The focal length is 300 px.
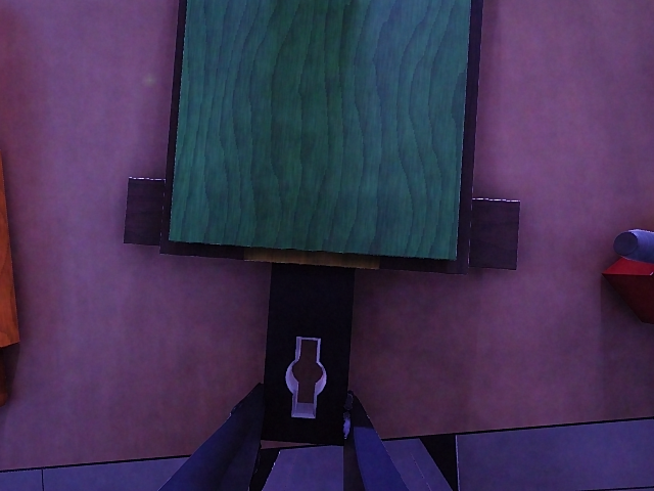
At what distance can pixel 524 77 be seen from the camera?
5.01 inches

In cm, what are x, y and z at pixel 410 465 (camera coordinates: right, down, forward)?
(15.6, 41.1, 55.4)

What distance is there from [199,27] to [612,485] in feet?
4.429

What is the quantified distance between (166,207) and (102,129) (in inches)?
3.15

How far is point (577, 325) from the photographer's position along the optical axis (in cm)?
12.4

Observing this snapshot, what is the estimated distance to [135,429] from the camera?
12.9 centimetres

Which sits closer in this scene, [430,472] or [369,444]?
[369,444]

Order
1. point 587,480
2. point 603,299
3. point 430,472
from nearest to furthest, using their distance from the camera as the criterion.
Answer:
point 603,299
point 430,472
point 587,480

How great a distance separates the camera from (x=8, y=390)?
0.131m

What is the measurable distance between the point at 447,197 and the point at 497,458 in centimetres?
108.9

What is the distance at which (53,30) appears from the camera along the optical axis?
0.440ft

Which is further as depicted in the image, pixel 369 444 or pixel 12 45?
pixel 12 45

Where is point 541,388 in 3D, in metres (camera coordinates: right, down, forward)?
(0.090, 0.060, 0.124)

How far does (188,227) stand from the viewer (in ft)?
0.266

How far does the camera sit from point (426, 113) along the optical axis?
80 millimetres

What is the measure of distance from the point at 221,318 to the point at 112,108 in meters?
0.105

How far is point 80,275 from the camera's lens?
13.1 cm

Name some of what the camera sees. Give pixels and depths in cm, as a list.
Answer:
- peg (631, 246): 9.5 cm
- black flat bar (324, 313): 9.1 cm
